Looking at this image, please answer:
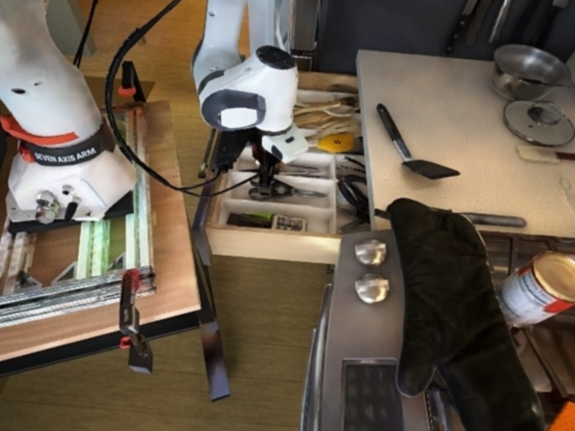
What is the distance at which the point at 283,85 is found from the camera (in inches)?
22.59

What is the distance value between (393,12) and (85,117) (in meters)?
0.869

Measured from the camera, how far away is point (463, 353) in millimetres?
458

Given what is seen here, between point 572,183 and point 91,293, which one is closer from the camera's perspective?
point 91,293

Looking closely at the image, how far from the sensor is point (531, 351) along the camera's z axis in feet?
1.877

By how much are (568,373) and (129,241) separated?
76.9 cm

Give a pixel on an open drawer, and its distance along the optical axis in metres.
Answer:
(273, 241), 0.759 metres

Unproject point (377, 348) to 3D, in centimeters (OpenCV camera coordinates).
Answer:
(13.9, 20.5, 52.2)

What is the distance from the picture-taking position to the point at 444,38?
1012mm

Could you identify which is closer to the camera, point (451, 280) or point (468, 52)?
point (451, 280)

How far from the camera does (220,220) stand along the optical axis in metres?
0.802

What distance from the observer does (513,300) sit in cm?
49.5

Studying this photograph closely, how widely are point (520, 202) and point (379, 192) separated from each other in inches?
12.00

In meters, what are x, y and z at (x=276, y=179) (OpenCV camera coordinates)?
(-0.029, -0.092, 0.870)

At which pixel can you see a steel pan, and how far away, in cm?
(529, 67), 98.5 cm

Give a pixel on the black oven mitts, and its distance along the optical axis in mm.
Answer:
(474,349), 460 mm

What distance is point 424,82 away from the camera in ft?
3.177

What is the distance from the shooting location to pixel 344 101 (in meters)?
1.051

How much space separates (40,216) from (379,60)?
37.28 inches

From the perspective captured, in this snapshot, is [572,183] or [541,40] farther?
[541,40]
